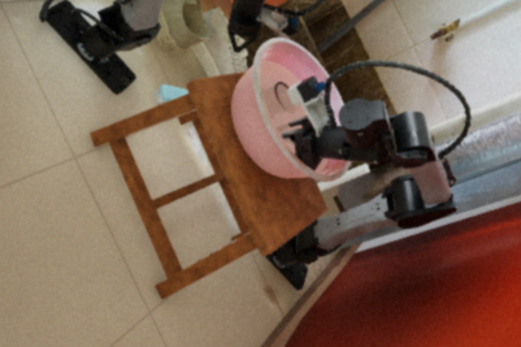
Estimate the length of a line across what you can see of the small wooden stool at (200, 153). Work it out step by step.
Physical size ≈ 28.4 cm
Edge pixels: (176, 98), (244, 254)
Size in pixels = √((244 - 176)² + (254 - 98)²) = 170 px
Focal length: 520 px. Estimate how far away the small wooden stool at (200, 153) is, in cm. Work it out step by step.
Distance = focal length × physical size / size in pixels = 520 × 28.4 / 170 = 86.9 cm
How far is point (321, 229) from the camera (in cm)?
112.6
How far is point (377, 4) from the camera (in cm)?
151.7
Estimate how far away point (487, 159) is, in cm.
139.2
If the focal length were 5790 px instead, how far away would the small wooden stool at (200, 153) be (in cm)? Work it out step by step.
Distance = focal length × physical size / size in pixels = 5790 × 28.4 / 170 = 967.3 cm
